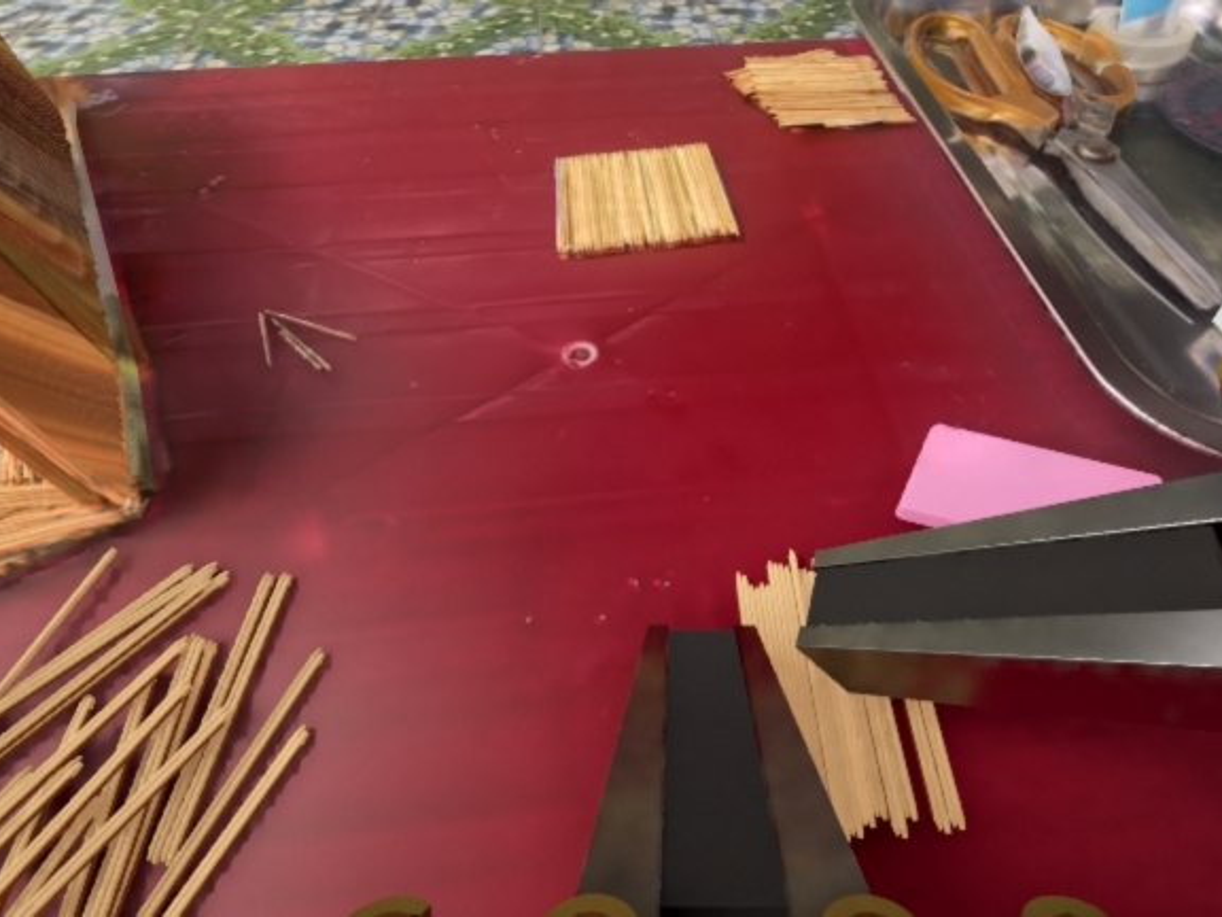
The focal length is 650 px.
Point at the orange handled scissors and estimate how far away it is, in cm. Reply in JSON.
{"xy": [1091, 128], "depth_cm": 26.2}
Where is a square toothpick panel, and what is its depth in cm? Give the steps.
Location: (669, 181)
Opposite edges: (555, 206), (723, 190)
Size in the image = √((723 − 555)² + (206 − 190)²) = 169 px
Real size ≈ 6.5 cm
Depth = focal length × real size ÷ size in the image = 650 × 6.5 ÷ 169 = 25.0 cm
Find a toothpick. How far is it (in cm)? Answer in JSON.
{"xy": [1, 886], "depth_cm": 11.6}
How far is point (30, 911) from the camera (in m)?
0.113
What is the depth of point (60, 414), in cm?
15.2
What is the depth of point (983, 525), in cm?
11.8
